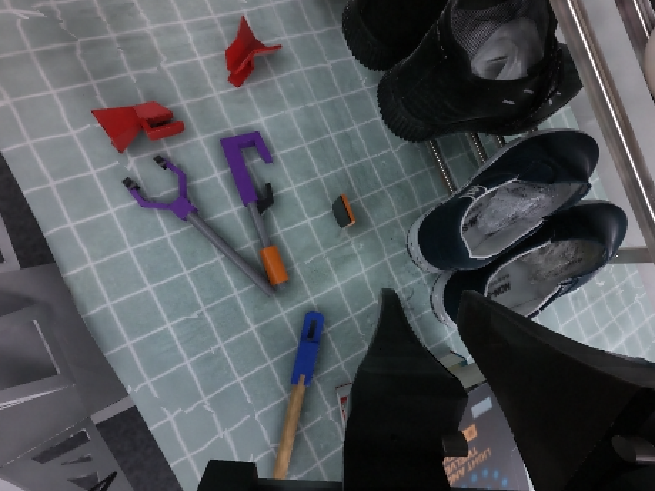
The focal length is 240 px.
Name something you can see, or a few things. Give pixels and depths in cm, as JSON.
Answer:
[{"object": "orange black block", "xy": [346, 214], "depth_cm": 27.5}, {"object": "black shoe", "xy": [507, 66], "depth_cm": 22.8}, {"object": "heel guide", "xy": [246, 43], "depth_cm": 30.6}, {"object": "purple hooked stick", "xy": [267, 254], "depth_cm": 28.1}, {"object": "navy canvas shoe", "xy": [531, 199], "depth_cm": 22.2}, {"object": "shoehorn handle", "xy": [284, 448], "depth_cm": 26.9}]

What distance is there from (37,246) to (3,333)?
2.539 ft

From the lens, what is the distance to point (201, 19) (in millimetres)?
316

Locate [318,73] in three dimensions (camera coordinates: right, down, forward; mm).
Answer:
(-9, -236, 336)

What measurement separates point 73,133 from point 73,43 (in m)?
0.102

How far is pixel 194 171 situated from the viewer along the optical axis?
0.297 meters

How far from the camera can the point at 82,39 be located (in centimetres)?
28.7

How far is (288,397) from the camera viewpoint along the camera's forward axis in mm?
290

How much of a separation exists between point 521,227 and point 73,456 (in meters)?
0.651

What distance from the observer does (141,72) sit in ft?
0.974

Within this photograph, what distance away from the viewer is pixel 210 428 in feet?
0.892

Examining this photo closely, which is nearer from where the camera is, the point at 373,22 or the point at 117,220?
the point at 373,22

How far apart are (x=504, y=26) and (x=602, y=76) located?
14.2 cm

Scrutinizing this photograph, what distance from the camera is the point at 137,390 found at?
0.262 m

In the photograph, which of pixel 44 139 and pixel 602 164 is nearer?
pixel 44 139

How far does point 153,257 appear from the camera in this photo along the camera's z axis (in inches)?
10.94

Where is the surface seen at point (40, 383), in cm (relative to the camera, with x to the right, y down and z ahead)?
(-39.9, 19.5, 34.7)

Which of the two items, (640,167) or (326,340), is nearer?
(640,167)
